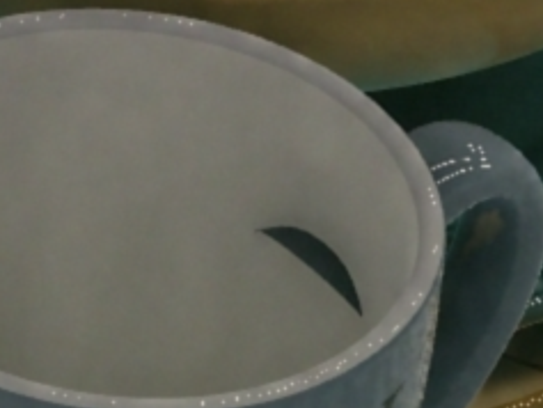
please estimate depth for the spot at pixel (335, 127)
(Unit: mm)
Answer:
About 521 mm
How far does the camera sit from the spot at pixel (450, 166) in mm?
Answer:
About 535 mm
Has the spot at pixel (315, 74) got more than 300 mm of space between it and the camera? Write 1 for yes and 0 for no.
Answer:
1
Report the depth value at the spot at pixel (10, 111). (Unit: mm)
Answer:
About 530 mm
